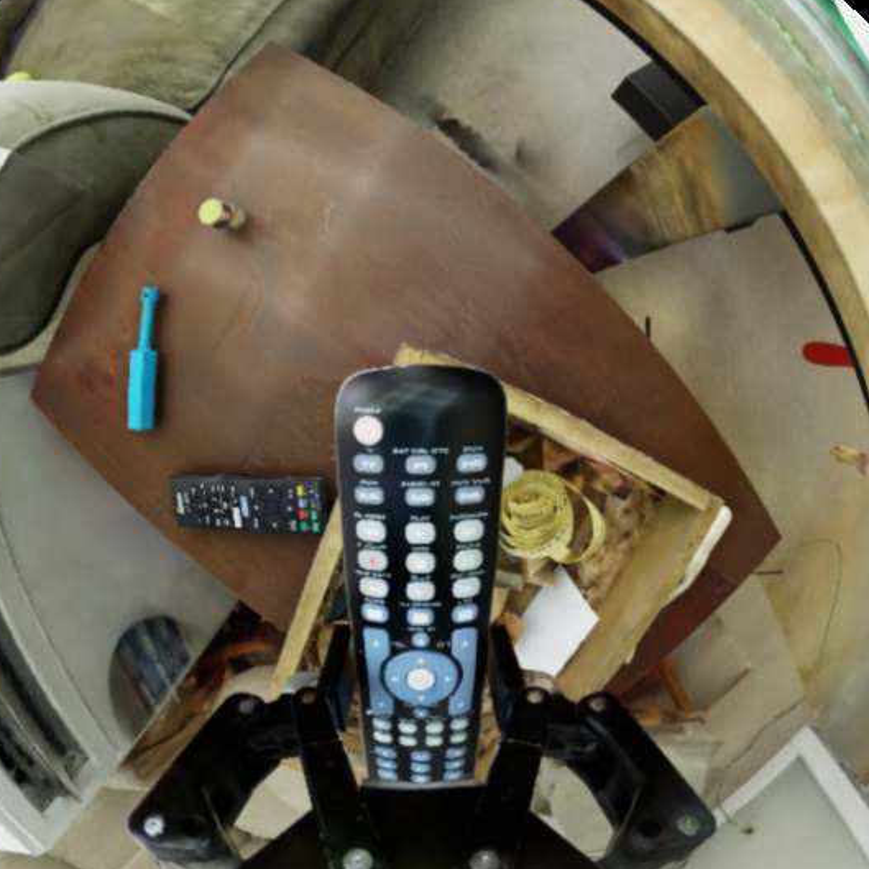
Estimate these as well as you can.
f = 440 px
(1) What is the forward (approach-axis) distance from the jaw tips to the yellow tape measure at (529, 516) (centimetres)? Round it. Leave out the unit.
Solution: 13
(2) What is the forward (approach-axis) distance from the jaw tips to the small black remote at (242, 491) (centimetres)? Round it. Leave out the unit.
Solution: 16
(3) I'm aiming for the small black remote at (242, 491): left or right from here?
Solution: left
(4) Which way should the end effector shift to line up with the yellow tape measure, left or right?
Solution: right
